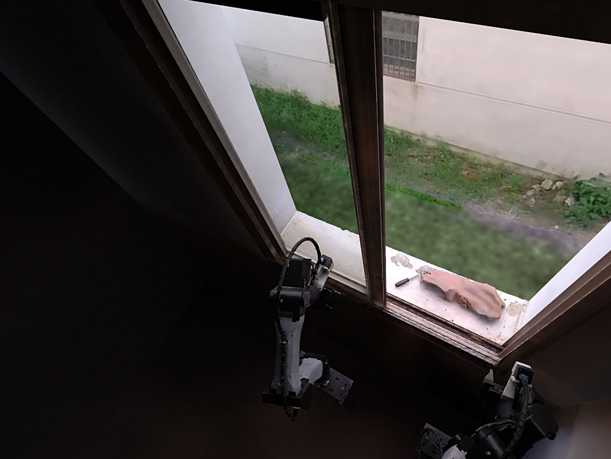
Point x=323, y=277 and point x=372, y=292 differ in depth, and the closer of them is point x=323, y=277.
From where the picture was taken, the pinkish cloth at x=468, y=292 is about 1280 millimetres away.
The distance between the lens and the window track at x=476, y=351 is 1182 millimetres.
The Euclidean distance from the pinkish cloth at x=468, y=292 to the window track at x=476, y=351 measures 196 millimetres.
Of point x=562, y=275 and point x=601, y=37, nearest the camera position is point x=601, y=37.
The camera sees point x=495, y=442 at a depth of 716 millimetres.
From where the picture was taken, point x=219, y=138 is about 877 millimetres away.
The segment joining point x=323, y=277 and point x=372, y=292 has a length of 269 millimetres.
